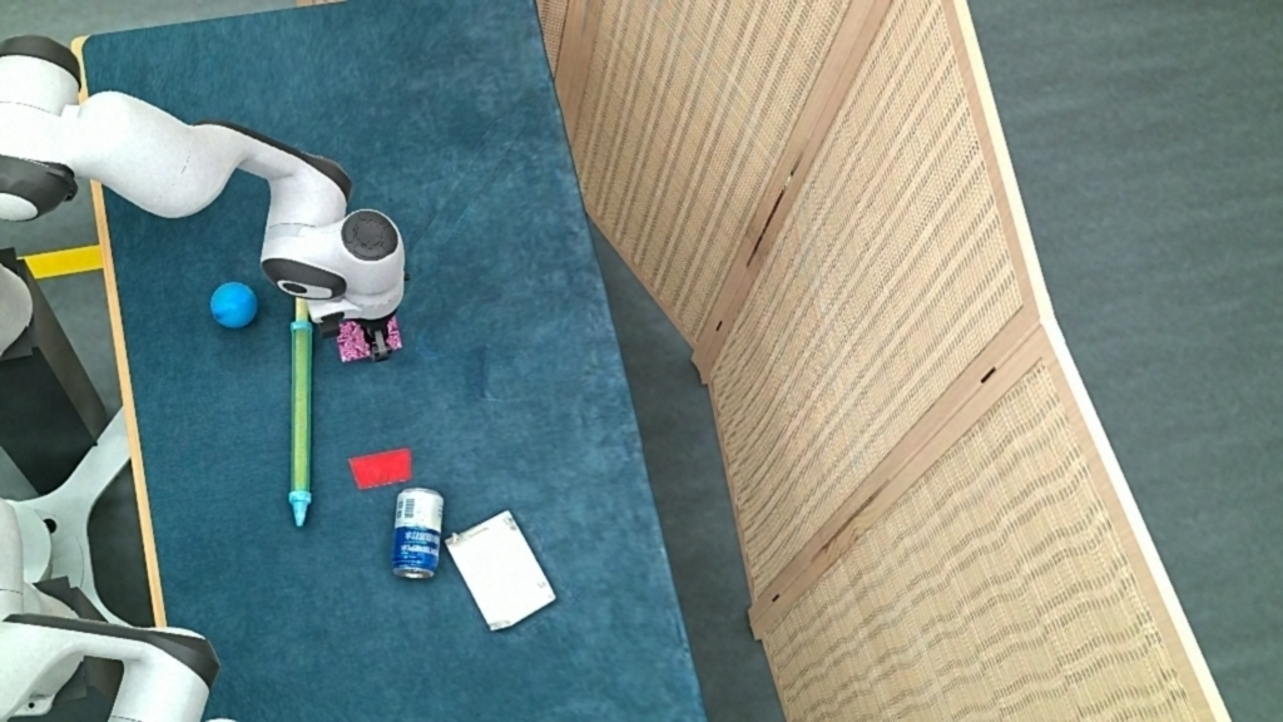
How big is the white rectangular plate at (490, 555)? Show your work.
Actual size ≈ 14.8 cm
Edges: (476, 525), (524, 616)
Size in pixels = sqrt((524 - 476)^2 + (616 - 525)^2) = 103 px
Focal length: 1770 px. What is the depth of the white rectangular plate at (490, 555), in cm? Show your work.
Distance = focal length * actual size / size in pixels = 1770 * 14.8 / 103 = 254.3 cm
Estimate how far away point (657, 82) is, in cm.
283.5
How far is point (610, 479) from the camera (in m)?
2.590
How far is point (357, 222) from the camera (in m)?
2.202
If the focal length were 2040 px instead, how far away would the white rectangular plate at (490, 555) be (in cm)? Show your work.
Distance = focal length * actual size / size in pixels = 2040 * 14.8 / 103 = 293.1 cm
